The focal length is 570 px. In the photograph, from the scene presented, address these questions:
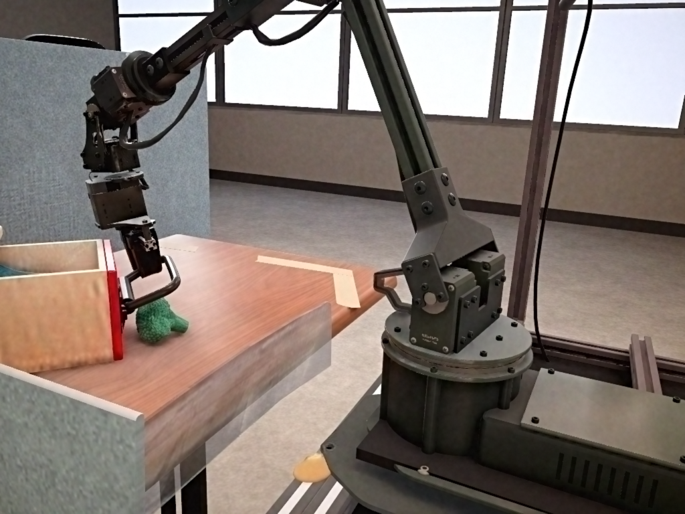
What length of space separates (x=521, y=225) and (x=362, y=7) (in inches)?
13.66

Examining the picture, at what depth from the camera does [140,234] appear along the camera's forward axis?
0.582m

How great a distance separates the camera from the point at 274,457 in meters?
1.493

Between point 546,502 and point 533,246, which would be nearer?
point 546,502

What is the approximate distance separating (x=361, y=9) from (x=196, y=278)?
0.475 metres

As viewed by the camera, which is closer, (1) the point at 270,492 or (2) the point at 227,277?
(2) the point at 227,277

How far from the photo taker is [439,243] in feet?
1.139

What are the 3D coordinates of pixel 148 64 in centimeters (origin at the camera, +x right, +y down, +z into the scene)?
(-17.0, -16.8, 49.7)

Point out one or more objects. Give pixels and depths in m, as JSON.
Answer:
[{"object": "green broccoli", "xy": [162, 318], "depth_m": 0.550}, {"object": "red-fronted drawer", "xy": [85, 310], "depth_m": 0.500}]

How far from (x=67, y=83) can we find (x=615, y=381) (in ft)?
2.511

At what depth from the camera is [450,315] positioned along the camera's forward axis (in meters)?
0.344

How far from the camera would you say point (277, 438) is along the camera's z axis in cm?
157.7

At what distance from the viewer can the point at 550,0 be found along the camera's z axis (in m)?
0.576

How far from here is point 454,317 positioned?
13.59 inches

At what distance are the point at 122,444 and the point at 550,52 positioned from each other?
21.98 inches

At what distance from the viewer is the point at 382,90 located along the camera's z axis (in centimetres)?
37.8

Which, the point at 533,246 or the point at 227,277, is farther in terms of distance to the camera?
the point at 227,277

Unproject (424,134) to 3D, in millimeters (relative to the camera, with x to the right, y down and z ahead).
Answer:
(55, -82, 382)
